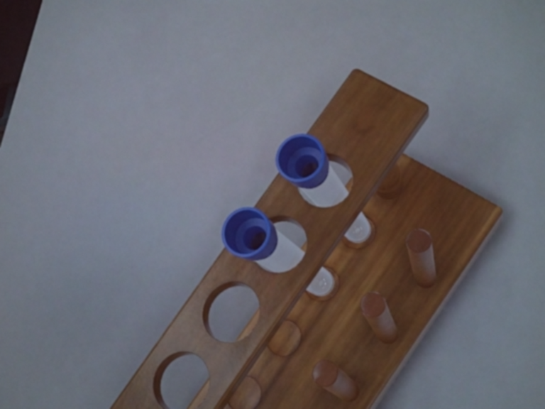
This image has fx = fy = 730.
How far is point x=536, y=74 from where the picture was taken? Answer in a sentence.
Point x=536, y=74 sits about 349 millimeters away.
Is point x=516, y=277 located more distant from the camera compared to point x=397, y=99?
yes
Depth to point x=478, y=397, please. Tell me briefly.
Somewhere near 307 millimeters.
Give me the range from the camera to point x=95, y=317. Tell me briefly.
Roughly 368 millimeters from the viewpoint.
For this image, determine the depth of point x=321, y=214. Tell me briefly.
Looks like 265 millimeters.
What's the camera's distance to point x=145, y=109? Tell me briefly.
About 403 millimeters from the camera.
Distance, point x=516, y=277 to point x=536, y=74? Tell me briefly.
approx 101 millimeters
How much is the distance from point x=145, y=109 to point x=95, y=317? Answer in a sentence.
I'd say 116 millimeters.
